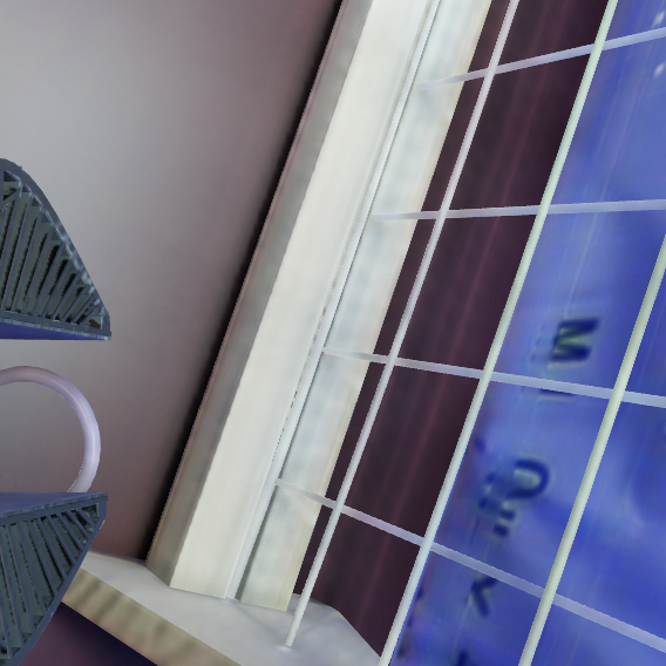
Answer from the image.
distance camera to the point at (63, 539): 0.175 metres.
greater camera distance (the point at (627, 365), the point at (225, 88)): The point at (225, 88).
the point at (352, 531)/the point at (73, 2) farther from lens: The point at (352, 531).
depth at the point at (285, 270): 0.354 metres.
